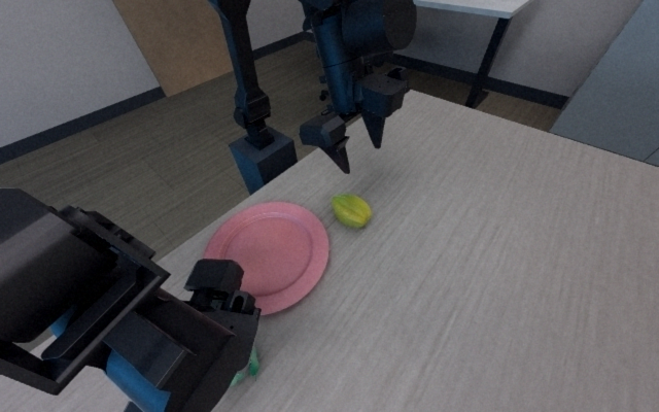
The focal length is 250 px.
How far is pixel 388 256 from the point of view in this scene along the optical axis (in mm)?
487

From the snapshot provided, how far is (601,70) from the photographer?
54.76 inches

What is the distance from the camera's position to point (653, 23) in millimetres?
1192

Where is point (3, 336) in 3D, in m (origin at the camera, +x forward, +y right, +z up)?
(0.121, -0.158, -0.063)

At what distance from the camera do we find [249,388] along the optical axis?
0.363 metres

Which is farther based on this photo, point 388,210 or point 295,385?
point 388,210

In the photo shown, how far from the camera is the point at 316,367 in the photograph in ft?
1.233

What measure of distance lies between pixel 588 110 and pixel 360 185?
6.032 ft

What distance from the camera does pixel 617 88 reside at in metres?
1.391

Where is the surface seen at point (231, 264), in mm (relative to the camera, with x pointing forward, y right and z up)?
(310, -122, -72)

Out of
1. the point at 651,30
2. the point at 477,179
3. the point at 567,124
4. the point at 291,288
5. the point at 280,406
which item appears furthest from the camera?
the point at 567,124

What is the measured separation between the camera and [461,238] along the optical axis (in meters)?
0.506

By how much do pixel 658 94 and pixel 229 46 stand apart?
2104mm

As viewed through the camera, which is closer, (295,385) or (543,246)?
(295,385)

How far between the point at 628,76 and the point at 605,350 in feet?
5.862

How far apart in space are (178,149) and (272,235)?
68.63 inches

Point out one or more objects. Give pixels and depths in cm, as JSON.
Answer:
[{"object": "starfruit", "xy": [347, 207], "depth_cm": 51.4}]

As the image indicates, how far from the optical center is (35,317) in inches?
5.11
